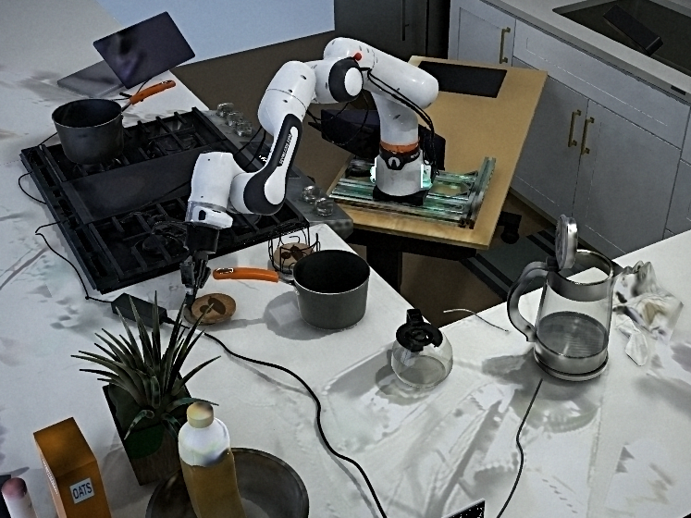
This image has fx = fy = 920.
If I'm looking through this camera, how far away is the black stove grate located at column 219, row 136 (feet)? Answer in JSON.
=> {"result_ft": 8.9}
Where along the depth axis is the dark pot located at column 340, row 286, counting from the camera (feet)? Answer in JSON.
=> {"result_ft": 7.0}
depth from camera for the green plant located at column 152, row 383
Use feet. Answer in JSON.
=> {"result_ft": 5.0}
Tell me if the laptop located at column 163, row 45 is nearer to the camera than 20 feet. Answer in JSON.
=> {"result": true}
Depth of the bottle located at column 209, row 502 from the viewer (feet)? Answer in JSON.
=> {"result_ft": 4.9}
